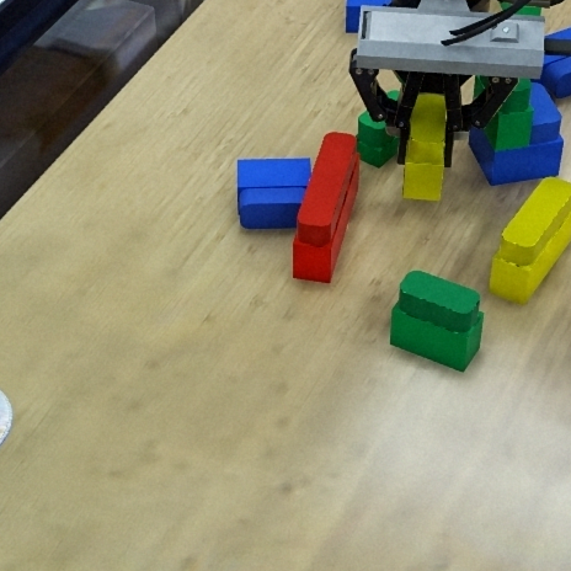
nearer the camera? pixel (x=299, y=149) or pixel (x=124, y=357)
pixel (x=124, y=357)
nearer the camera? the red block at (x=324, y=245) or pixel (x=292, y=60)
red block at (x=324, y=245)
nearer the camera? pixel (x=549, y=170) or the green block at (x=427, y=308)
green block at (x=427, y=308)
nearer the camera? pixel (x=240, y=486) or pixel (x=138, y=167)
pixel (x=240, y=486)
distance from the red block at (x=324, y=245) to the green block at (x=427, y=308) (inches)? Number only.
4.6
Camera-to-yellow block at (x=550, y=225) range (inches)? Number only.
45.6
